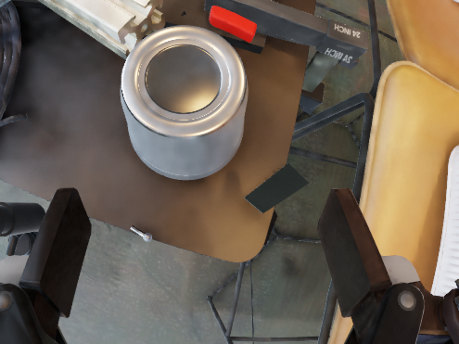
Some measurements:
**Do I correct left or right to get aligned with the metal cup?
[A] left [B] right**
A

**What is the current distance between the fingertips and the spot at (382,164)?
[A] 112mm [B] 66mm [C] 190mm [D] 320mm**
C

**Report fingertip-to-spot at (387,88) range.
[A] 206mm [B] 103mm [C] 146mm**
A

